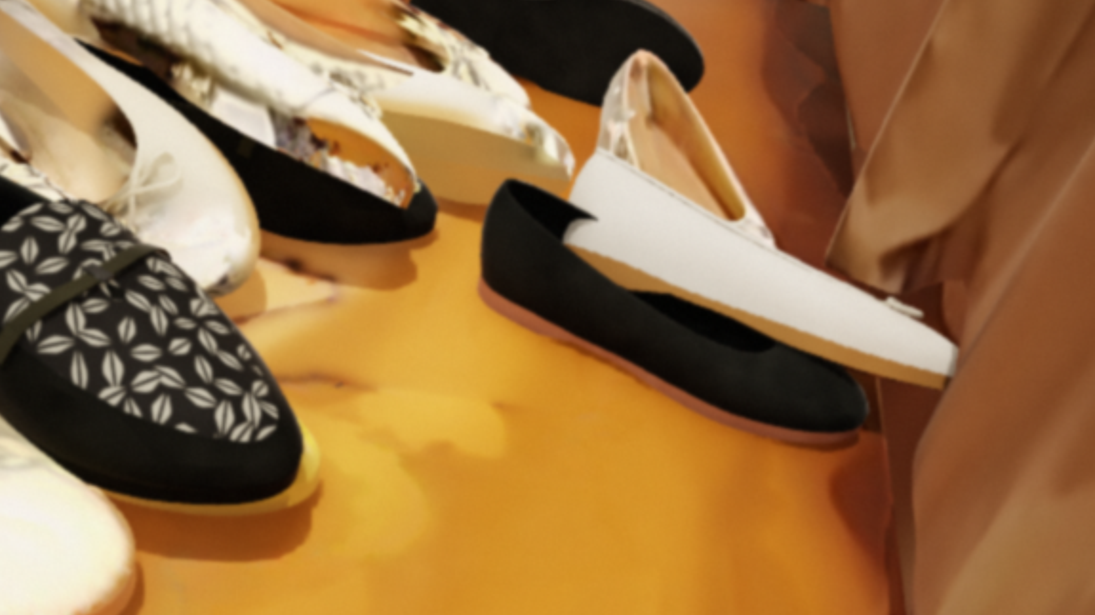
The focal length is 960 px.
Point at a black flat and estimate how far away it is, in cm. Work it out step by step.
Location: (758, 396)
Endpoints: (481, 232), (862, 422)
Span in pixels = √((862 − 481)² + (422 − 232)²) = 426 px
Physical span ≈ 21.6 cm
Depth = focal length × physical span ÷ span in pixels = 960 × 21.6 ÷ 426 = 48.7 cm
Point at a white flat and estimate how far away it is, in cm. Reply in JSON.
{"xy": [688, 261], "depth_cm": 50.2}
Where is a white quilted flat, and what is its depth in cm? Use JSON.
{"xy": [159, 29], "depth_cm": 45.3}
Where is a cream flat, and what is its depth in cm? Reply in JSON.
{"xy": [19, 61], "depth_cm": 50.4}
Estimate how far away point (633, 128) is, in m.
0.627
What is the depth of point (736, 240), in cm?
49.8
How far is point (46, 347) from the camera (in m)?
0.316
